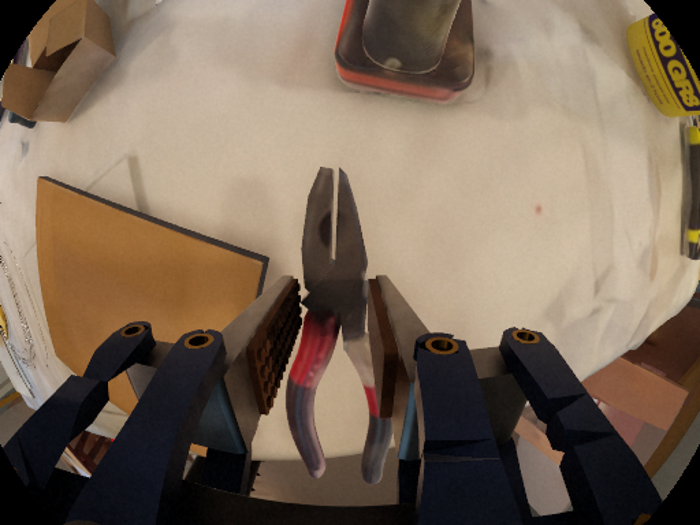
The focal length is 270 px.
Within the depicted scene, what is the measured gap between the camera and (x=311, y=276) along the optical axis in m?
0.103

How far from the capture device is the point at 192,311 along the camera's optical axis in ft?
0.475

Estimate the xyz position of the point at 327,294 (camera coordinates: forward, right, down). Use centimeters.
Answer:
(10.4, -0.9, 1.2)

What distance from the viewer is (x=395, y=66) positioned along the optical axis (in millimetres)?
93

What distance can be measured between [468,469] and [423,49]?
0.402ft

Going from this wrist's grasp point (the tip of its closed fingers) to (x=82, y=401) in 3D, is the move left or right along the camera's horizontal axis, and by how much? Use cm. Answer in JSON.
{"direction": "left", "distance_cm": 3.2}

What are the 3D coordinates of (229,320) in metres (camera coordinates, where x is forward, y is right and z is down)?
(0.145, -0.070, 0.034)

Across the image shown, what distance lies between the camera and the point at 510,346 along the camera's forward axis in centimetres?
4.2

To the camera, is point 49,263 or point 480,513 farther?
point 49,263

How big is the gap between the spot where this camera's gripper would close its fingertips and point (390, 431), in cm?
7.7

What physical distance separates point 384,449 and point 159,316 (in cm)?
16.2

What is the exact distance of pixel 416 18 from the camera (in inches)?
2.49

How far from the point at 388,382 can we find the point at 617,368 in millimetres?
1003

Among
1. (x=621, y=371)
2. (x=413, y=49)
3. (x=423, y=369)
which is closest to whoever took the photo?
(x=423, y=369)

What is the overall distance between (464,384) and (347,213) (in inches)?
2.92

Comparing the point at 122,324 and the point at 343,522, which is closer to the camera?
the point at 343,522

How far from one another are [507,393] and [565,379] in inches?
0.55

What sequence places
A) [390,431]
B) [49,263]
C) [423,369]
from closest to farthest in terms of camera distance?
1. [423,369]
2. [390,431]
3. [49,263]

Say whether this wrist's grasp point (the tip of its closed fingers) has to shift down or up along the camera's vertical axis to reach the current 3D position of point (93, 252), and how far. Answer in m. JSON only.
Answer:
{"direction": "up", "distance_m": 0.024}

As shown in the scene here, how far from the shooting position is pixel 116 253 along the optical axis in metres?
0.138

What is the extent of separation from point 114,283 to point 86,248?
0.041 m

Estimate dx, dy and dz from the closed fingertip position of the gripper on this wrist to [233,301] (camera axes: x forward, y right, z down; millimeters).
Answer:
(37, -59, 6)

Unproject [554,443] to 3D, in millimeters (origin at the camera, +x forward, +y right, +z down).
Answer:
(22, 26, 23)

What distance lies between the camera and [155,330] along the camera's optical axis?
151 mm

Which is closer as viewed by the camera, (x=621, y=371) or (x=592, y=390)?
(x=621, y=371)

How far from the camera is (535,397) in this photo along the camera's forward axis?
3.0 centimetres

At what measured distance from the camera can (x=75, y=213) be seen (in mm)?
131
